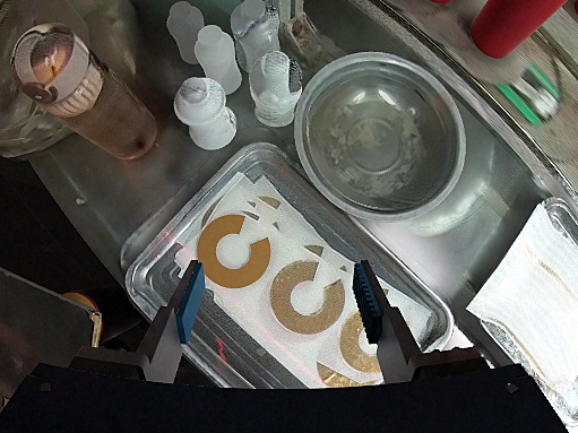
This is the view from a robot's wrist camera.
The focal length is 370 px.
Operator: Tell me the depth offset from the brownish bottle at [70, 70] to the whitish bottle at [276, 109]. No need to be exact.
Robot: ~16 cm.
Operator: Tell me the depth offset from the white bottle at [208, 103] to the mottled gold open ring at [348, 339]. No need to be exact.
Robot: ~6 cm.
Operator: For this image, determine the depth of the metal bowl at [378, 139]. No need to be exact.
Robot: ~44 cm.
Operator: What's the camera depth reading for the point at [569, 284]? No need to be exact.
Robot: ~40 cm.
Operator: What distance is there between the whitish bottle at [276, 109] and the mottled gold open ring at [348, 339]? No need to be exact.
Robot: ~28 cm.
